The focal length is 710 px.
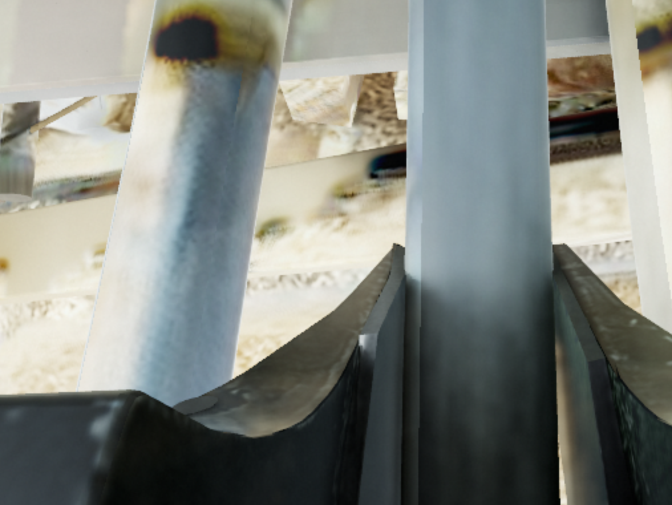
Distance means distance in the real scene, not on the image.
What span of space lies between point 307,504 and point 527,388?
53 mm

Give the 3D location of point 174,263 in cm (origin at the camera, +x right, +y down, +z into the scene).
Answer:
(-3.6, 0.2, 17.4)

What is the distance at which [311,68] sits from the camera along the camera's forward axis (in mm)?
238

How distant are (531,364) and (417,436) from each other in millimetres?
22

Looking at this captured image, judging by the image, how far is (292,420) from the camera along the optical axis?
0.235 feet

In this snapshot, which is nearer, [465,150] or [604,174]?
[465,150]

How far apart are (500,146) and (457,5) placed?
1.09 inches

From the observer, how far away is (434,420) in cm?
11.6

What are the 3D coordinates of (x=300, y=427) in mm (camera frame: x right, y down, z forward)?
(-3, 16, 70)

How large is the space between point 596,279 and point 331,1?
14.9 centimetres

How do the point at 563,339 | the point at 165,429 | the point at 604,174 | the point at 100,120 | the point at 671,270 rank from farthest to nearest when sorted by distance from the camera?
the point at 100,120, the point at 604,174, the point at 671,270, the point at 563,339, the point at 165,429

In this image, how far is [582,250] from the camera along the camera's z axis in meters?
0.752

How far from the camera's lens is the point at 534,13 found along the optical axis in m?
0.125

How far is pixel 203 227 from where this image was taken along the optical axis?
0.578 ft

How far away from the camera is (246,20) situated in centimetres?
18.4

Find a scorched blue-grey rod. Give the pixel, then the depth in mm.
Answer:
(202, 177), 177 mm

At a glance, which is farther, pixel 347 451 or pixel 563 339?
pixel 563 339

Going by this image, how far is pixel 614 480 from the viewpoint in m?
0.080
